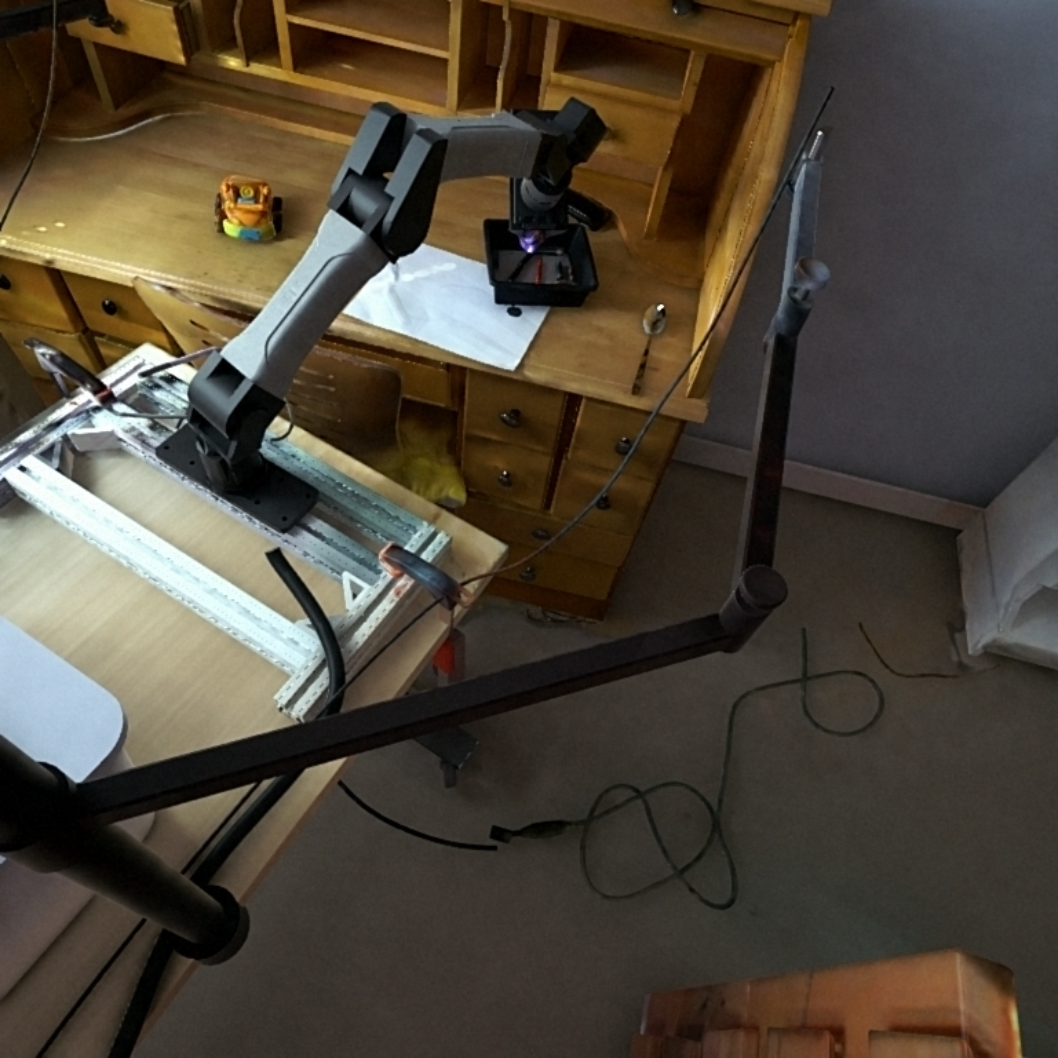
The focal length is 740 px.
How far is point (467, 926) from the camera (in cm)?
137.2
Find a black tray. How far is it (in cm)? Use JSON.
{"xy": [492, 230], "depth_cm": 123.1}
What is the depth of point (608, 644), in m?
0.448
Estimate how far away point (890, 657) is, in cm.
179.4
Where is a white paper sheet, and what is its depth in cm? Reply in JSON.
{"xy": [423, 303], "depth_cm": 116.1}
